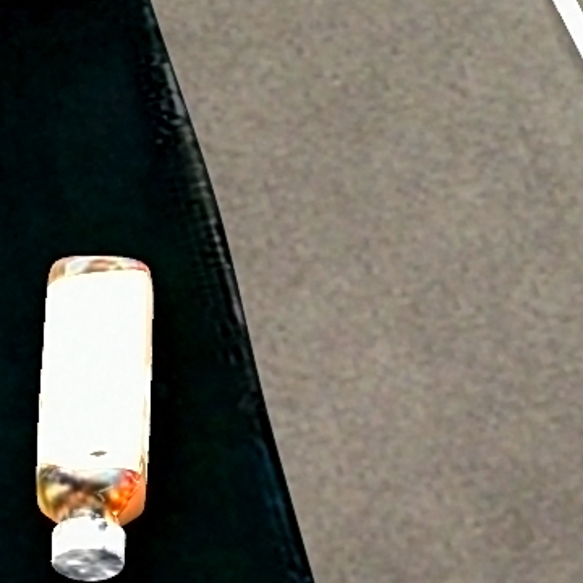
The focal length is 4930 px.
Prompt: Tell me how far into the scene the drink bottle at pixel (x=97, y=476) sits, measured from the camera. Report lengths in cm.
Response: Estimated at 268 centimetres.

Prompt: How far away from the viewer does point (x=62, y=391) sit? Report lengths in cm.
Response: 270 centimetres from the camera.

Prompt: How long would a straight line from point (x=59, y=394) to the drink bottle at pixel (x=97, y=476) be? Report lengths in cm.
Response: About 6 centimetres apart.

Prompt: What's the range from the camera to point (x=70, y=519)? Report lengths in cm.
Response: Point (x=70, y=519) sits about 268 centimetres away.

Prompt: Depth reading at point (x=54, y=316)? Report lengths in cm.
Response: Somewhere near 273 centimetres.

